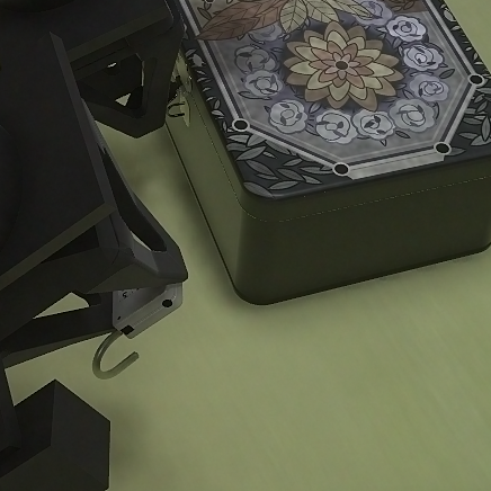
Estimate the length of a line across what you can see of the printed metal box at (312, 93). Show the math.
Actual size ≈ 14.6 cm
Endpoints: (166, 129), (477, 53)
Size in the image = √((477 - 166)² + (129 - 53)²) = 320 px
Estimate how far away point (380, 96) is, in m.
0.615
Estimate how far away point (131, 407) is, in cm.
58.5
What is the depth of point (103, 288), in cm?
44.9
